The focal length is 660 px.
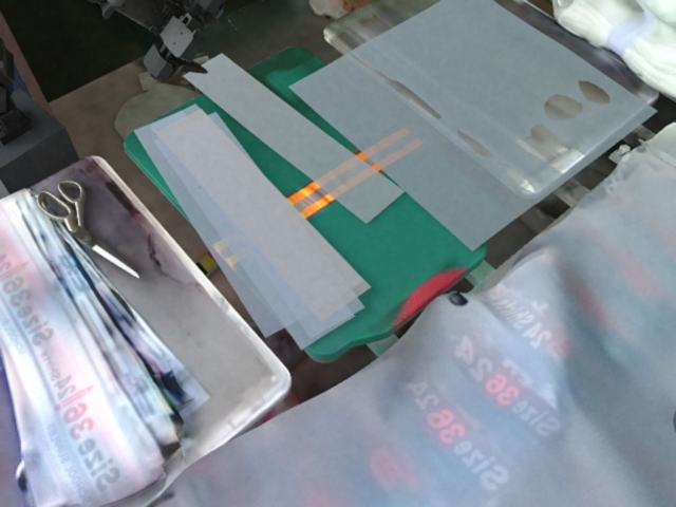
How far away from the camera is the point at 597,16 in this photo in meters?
1.288

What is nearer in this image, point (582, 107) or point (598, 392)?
point (598, 392)

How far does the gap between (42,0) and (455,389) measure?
1.810 m

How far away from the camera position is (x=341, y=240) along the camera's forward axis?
41.80 inches

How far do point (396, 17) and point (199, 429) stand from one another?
3.006 feet

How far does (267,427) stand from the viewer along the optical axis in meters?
0.870

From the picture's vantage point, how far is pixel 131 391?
0.897m

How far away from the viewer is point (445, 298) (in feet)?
3.179

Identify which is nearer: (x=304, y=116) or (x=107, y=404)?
(x=107, y=404)

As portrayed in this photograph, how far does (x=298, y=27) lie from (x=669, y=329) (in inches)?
75.55

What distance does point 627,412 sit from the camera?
0.905m

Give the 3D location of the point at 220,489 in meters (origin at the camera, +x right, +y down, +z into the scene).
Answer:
(-0.145, 0.290, 0.815)

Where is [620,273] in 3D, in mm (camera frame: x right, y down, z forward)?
(437, 30, 1025)

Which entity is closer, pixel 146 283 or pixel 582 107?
pixel 146 283

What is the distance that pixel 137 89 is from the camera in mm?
2336

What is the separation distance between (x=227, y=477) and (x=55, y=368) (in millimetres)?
304

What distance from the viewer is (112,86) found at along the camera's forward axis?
7.678ft
